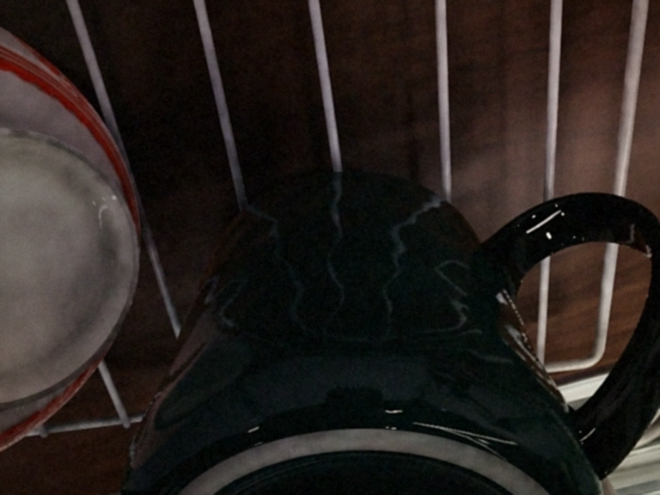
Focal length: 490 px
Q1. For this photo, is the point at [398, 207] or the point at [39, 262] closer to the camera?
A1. point at [39, 262]

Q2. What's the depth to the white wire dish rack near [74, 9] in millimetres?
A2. 122

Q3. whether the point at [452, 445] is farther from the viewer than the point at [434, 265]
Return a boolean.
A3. False

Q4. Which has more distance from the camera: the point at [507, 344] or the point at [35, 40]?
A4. point at [35, 40]

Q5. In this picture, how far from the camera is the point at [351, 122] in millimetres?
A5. 162

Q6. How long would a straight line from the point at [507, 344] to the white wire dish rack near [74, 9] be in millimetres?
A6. 125

